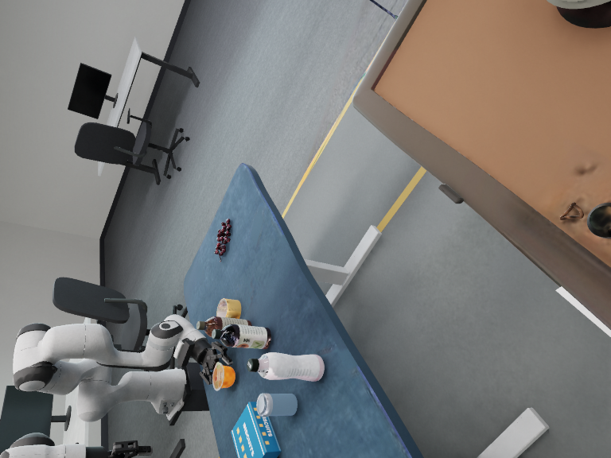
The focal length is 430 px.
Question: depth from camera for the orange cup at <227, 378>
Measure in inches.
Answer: ~56.7 inches

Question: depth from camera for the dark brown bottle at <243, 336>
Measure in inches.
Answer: ~50.4 inches

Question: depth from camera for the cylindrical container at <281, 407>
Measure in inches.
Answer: ~44.5 inches

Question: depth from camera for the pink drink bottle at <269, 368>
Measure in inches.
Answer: ~39.9 inches

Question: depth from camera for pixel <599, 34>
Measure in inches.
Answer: ~27.3 inches

